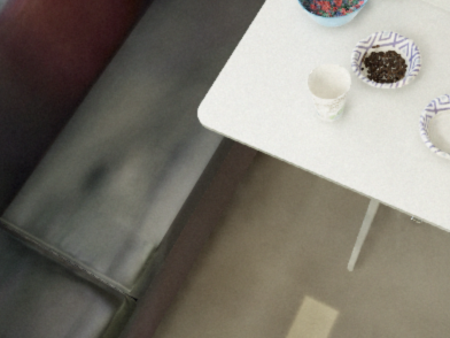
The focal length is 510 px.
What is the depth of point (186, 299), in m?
1.783
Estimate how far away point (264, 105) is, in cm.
116.0
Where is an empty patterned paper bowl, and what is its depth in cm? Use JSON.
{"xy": [449, 133], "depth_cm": 106.0}
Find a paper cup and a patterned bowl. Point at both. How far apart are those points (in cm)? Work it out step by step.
Paper cup: at (327, 86), depth: about 110.2 cm
Patterned bowl: at (397, 43), depth: about 114.3 cm
Difference across the image: about 19.6 cm
Depth difference = 114.3 - 110.2 = 4.1 cm
Distance = sqrt(difference across the image^2 + depth difference^2) = sqrt(19.6^2 + 4.1^2) = 20.0 cm
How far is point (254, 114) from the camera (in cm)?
115.5
